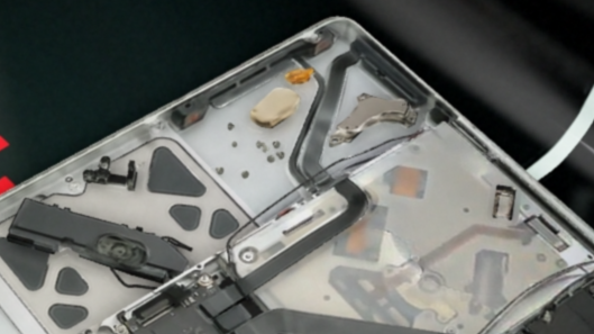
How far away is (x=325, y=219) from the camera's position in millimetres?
683

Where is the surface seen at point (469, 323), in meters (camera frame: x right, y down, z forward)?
(0.071, 0.064, 0.648)

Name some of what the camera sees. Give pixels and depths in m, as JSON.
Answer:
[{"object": "silver metal bracket", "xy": [361, 119], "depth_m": 0.731}, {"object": "black speaker", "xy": [149, 262], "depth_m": 0.673}]

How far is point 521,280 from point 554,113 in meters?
0.110

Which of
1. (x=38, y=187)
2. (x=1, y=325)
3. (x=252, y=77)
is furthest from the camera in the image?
(x=252, y=77)

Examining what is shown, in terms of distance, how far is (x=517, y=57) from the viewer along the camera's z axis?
75.4 centimetres

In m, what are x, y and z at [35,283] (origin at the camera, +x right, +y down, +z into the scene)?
(-0.111, 0.050, 0.672)

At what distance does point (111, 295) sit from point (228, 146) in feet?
0.320

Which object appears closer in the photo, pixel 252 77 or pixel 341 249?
pixel 341 249

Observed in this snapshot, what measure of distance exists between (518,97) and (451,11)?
0.056m

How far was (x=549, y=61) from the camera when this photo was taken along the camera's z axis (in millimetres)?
743

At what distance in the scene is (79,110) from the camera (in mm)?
749

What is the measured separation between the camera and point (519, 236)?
0.678 meters

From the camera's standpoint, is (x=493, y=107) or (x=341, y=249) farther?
(x=493, y=107)

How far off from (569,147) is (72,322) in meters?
0.244

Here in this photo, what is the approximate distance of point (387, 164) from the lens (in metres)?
0.704

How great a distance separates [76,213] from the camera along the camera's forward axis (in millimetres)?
690

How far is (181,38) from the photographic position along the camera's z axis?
78.1cm
